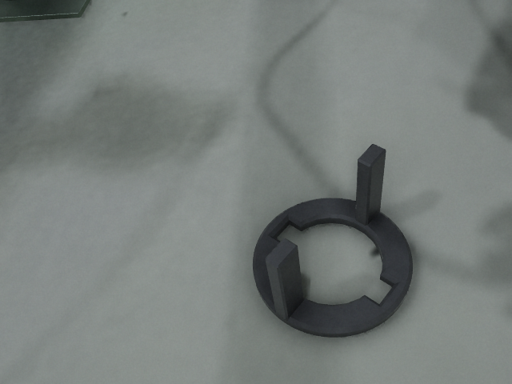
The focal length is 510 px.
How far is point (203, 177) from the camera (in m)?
0.202
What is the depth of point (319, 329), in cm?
15.1
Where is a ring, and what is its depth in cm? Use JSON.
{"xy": [357, 319], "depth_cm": 15.0}
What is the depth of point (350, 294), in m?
0.162
